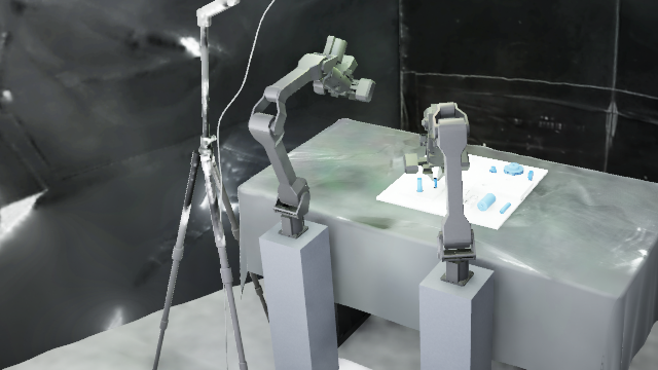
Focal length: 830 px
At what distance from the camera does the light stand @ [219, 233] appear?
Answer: Around 8.2 feet.
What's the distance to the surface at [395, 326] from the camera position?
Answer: Around 10.2 feet.
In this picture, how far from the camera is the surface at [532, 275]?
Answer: Around 6.8 feet.
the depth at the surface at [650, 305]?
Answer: Around 7.3 feet.
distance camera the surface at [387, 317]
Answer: Around 7.9 feet.
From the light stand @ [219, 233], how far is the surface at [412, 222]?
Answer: Around 1.9 feet.
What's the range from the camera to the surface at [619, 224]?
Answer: Around 7.3 feet.
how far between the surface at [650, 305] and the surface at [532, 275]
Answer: Around 1.3 feet.
